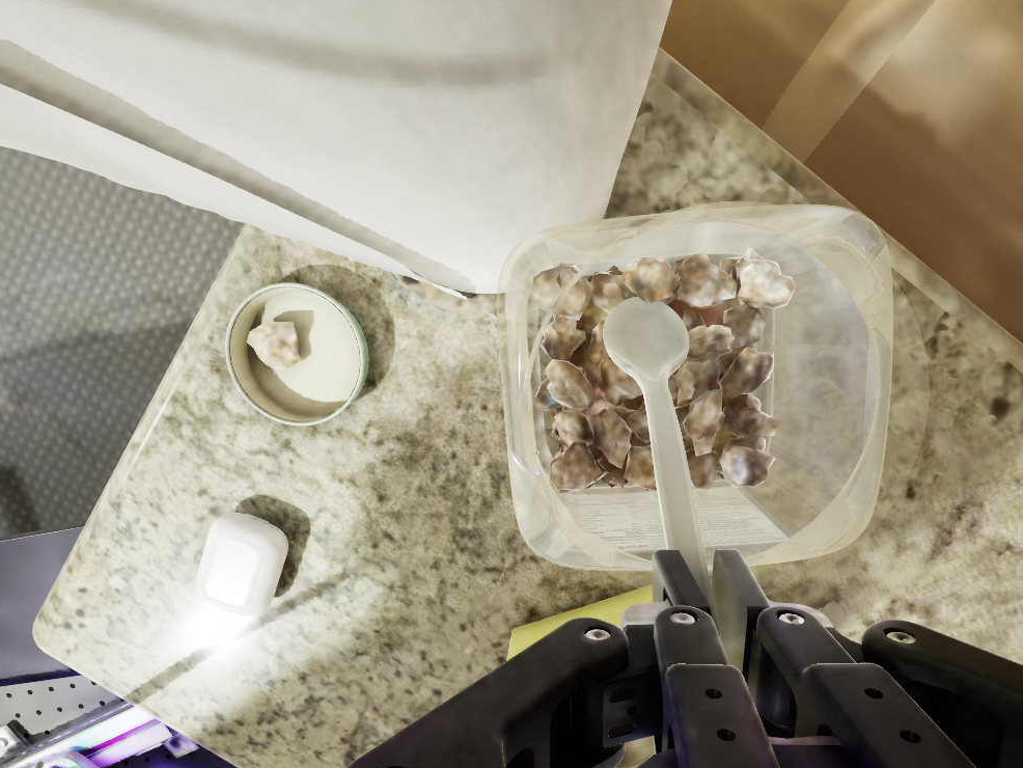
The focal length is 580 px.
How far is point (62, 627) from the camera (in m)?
0.37
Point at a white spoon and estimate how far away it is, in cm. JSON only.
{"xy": [659, 330], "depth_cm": 26.1}
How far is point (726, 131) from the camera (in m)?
0.29
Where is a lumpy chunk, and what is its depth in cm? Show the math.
Location: (714, 279)
Opposite edges: (680, 277), (736, 283)
Span in the image = √((736 − 680)² + (283 − 277)²) = 56 px
Physical span ≈ 2.4 cm
Depth = focal length × physical span / span in the image = 580 × 2.4 / 56 = 24.9 cm
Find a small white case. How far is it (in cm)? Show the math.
Location: (249, 546)
Opposite edges: (226, 610), (256, 516)
Span in the image = √((256 − 226)² + (610 − 516)²) = 99 px
Physical span ≈ 5.8 cm
Depth = focal length × physical span / span in the image = 580 × 5.8 / 99 = 34.0 cm
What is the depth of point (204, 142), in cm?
7.8
